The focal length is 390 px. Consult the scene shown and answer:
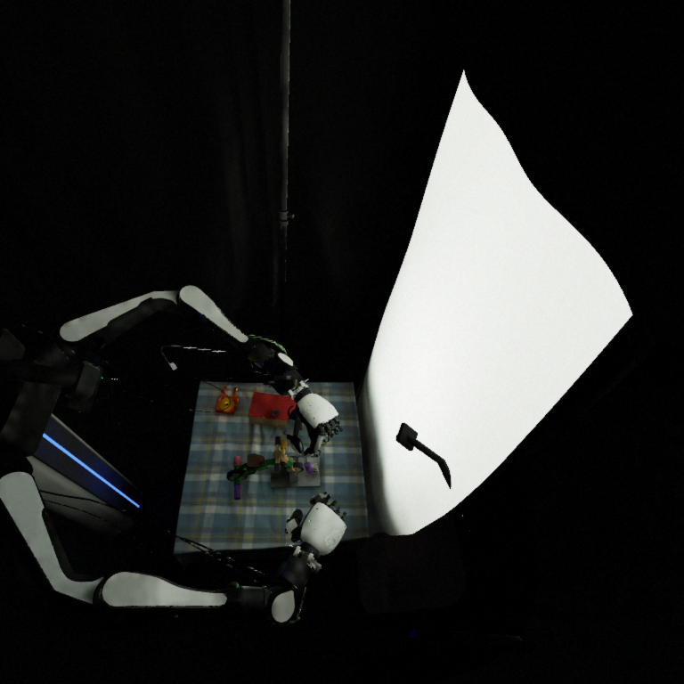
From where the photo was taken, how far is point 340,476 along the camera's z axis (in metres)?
1.161

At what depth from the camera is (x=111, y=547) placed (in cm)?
142.7

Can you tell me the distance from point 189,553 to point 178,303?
652 mm

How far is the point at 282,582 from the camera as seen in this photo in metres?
0.778

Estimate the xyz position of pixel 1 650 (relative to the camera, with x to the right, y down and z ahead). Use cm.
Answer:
(-123.4, 111.8, 141.0)

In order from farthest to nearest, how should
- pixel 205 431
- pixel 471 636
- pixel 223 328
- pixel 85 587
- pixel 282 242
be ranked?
pixel 205 431, pixel 282 242, pixel 223 328, pixel 471 636, pixel 85 587

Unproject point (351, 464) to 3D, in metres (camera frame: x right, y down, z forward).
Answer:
(0.029, 0.373, 1.187)

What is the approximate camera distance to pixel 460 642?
87.3 centimetres

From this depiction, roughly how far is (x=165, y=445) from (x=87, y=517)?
2.222 ft

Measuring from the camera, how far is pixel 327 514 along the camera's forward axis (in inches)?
34.49

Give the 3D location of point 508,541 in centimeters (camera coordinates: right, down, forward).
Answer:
(77.9, 93.2, 181.6)

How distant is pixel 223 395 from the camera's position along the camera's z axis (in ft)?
4.103

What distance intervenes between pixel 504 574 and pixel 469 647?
334mm

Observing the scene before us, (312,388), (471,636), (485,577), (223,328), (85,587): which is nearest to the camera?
(85,587)

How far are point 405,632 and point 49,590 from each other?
43.01 inches

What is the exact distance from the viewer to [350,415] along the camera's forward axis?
127.9 centimetres

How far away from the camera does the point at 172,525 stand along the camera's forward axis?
59.18 inches

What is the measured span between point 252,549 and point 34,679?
1119mm

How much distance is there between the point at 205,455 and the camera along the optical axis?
1153 mm

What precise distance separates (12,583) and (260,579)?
0.958 m

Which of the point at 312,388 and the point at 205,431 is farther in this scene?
the point at 312,388

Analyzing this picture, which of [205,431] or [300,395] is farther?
[205,431]

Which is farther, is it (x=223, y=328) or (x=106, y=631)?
(x=223, y=328)
